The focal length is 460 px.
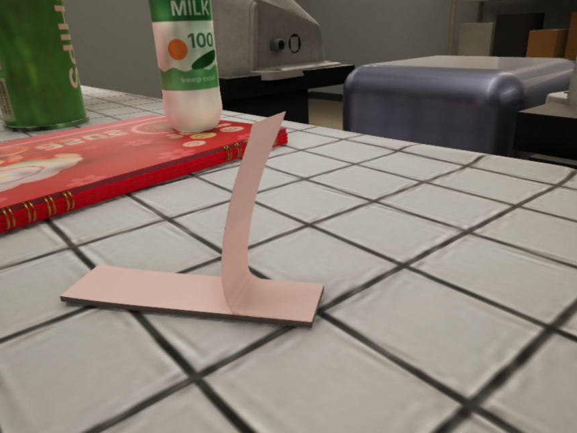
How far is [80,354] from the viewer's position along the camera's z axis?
0.116 metres

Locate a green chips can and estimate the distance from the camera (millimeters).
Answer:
(27, 84), 372 millimeters

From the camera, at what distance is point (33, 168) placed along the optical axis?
0.240 metres

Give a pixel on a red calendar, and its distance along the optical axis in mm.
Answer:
[68, 159], 254 mm

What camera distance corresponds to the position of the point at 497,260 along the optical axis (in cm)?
14.9

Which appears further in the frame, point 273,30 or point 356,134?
point 273,30

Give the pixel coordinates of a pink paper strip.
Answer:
(243, 291)

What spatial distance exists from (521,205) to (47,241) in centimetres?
19.1

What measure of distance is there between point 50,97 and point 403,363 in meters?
0.374

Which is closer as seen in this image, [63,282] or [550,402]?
[550,402]

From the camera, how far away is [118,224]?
19.3 cm

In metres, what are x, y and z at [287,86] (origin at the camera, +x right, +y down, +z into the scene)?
(-0.001, -0.159, 0.569)

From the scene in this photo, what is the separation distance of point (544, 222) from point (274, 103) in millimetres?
448

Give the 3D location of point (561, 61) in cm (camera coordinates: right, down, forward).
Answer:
(29.6, -16.9, 49.4)

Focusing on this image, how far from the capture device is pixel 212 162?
265 millimetres

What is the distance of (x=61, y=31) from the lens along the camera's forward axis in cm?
38.1

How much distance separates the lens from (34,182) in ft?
0.712

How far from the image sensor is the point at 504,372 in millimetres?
102

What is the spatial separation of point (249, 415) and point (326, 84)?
1.832 feet
